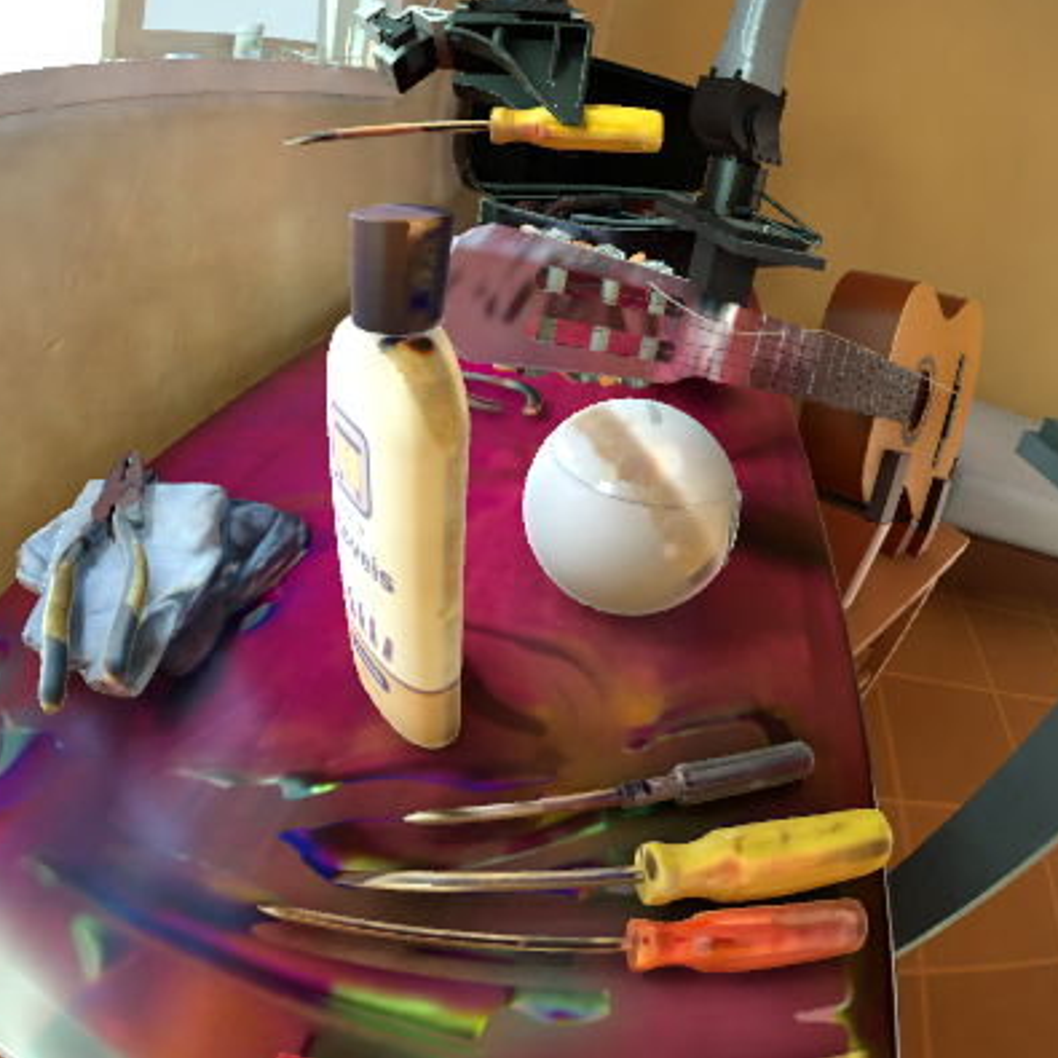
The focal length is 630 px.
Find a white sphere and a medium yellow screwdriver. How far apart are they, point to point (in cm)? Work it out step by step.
White sphere: pixel (644, 486), depth: about 25.6 cm
Medium yellow screwdriver: pixel (799, 855), depth: about 18.0 cm
Offset in the image plane: about 13.2 cm
Depth offset = 25.6 - 18.0 = 7.6 cm
Distance = sqrt(offset in the image plane^2 + depth offset^2) = sqrt(13.2^2 + 7.6^2) = 15.2 cm
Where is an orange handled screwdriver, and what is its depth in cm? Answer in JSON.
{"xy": [654, 946], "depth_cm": 15.7}
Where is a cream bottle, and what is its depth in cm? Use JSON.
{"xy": [389, 518], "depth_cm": 15.9}
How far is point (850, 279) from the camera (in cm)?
66.5
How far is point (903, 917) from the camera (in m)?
0.331
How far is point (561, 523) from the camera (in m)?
0.267
